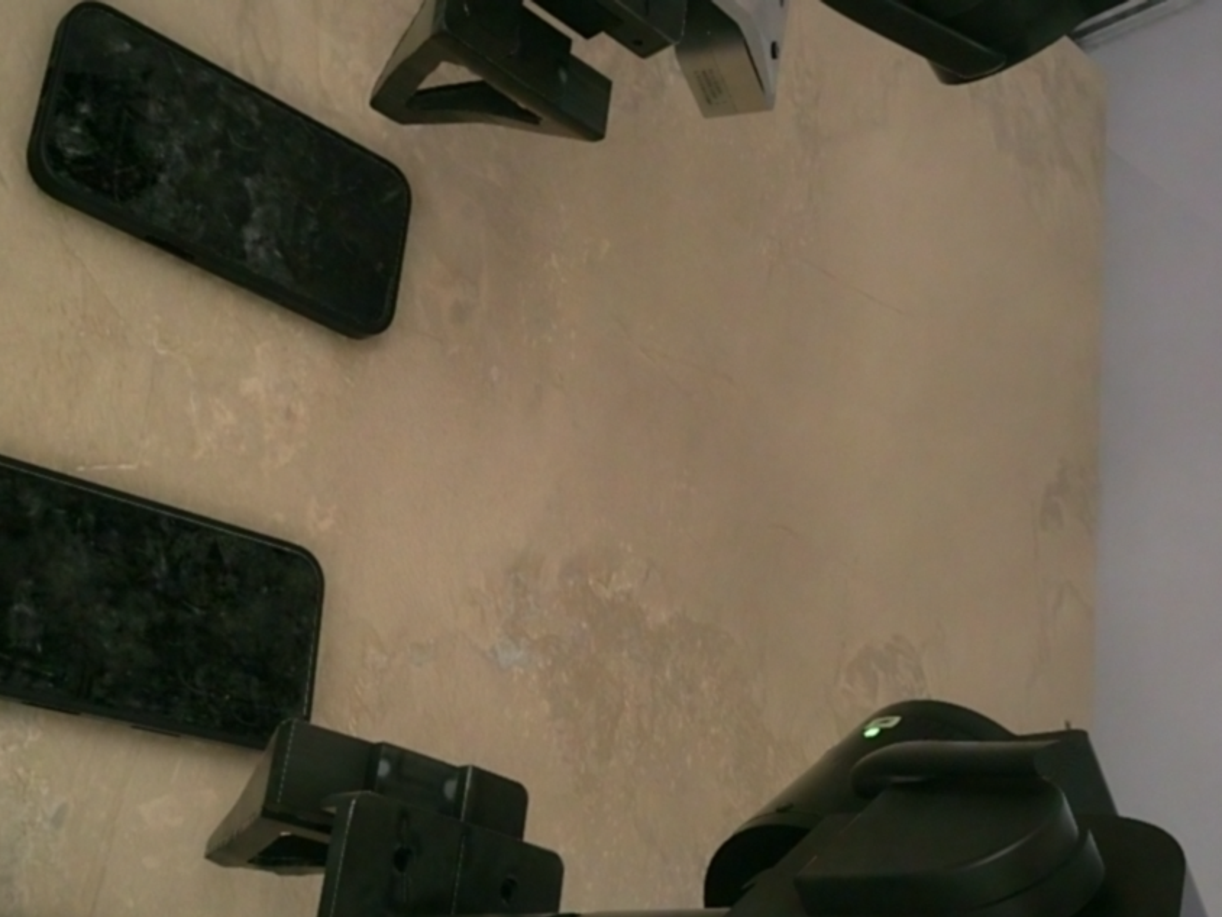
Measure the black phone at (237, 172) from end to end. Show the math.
Actual size ≈ 14.4 cm
Edges: (60, 84), (398, 253)
Size in pixels = √((398 − 60)² + (253 − 84)²) = 378 px
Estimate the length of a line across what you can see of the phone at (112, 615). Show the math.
Actual size ≈ 7.0 cm
Edges: (93, 705), (136, 504)
Size in pixels = √((136 − 93)² + (705 − 504)²) = 206 px
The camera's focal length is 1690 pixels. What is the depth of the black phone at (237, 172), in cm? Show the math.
Distance from the camera = focal length × actual size ÷ size in pixels = 1690 × 14.4 ÷ 378 = 64.4 cm
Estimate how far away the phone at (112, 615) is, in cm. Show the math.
Distance from the camera = focal length × actual size ÷ size in pixels = 1690 × 7.0 ÷ 206 = 57.4 cm
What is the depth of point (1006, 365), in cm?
96.3
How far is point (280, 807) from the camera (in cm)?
39.4
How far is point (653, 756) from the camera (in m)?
0.723
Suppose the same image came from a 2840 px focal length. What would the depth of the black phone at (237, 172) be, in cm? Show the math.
Distance from the camera = focal length × actual size ÷ size in pixels = 2840 × 14.4 ÷ 378 = 108.2 cm
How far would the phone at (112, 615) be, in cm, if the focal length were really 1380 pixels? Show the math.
Distance from the camera = focal length × actual size ÷ size in pixels = 1380 × 7.0 ÷ 206 = 46.9 cm
